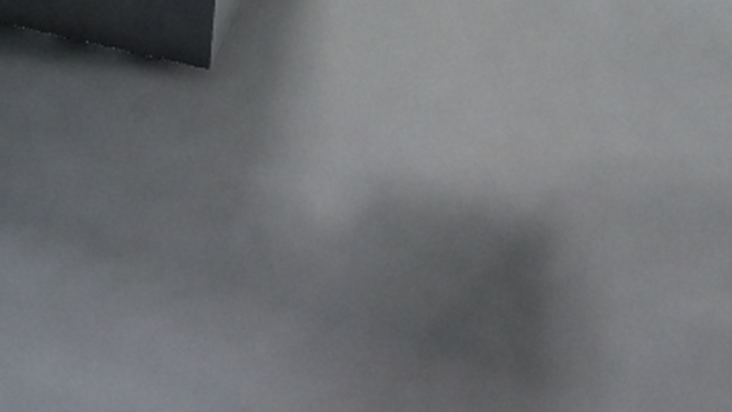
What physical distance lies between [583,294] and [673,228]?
0.023 meters

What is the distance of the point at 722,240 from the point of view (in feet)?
1.226

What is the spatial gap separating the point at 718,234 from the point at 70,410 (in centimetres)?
10.9

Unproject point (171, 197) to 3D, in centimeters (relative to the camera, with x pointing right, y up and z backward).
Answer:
(-3.0, 0.1, -36.8)

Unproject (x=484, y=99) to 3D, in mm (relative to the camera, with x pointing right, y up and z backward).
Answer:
(20, 18, -394)

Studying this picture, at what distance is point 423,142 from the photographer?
1.260 feet

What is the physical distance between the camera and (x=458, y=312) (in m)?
0.355

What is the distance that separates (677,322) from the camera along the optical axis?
0.359 metres

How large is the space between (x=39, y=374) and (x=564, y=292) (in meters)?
0.081

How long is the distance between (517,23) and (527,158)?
0.036m

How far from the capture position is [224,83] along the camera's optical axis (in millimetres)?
390

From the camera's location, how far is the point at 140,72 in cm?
39.0

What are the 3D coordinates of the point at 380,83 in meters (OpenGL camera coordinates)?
(0.002, 0.020, -0.394)

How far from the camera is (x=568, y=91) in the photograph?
1.307ft

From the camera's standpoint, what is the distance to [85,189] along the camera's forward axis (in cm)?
36.7

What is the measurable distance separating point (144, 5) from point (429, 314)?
0.073 metres

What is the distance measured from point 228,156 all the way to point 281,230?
19 millimetres

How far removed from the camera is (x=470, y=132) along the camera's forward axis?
0.387 metres
